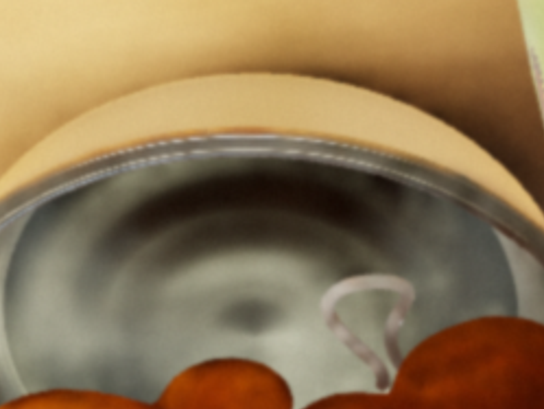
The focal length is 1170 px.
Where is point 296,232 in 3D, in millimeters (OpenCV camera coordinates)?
(3, 4, 166)

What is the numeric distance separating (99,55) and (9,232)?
3.1 centimetres

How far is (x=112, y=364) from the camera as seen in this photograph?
18.0 centimetres

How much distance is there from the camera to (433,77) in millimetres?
154

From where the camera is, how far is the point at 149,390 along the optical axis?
182 mm

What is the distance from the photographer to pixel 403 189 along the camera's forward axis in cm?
16.2

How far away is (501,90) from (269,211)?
1.37 inches

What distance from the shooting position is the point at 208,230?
6.52 inches

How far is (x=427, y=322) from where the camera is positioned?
17.4 centimetres

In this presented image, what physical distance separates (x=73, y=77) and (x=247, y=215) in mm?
31

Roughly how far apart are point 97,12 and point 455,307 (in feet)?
0.219

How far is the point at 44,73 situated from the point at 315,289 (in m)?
0.050

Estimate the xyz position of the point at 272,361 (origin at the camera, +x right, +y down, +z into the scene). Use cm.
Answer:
(0.0, 2.4, 17.9)

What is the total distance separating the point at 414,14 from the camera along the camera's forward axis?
0.490 feet

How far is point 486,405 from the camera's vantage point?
13.1 centimetres

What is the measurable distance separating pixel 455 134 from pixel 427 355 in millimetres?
30

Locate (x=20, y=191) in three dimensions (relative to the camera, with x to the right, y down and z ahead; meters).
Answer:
(-0.028, -0.002, 0.131)

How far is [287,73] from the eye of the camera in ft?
0.506
